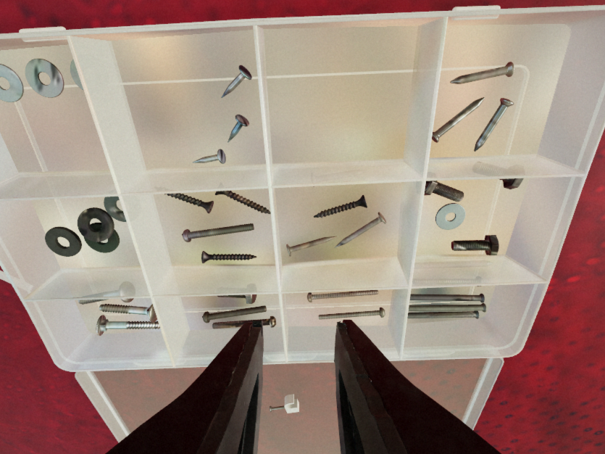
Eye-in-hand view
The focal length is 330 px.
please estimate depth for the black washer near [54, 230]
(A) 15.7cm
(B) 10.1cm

(A)

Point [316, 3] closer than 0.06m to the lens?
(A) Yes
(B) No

(B)

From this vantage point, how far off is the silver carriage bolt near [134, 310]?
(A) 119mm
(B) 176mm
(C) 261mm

(B)

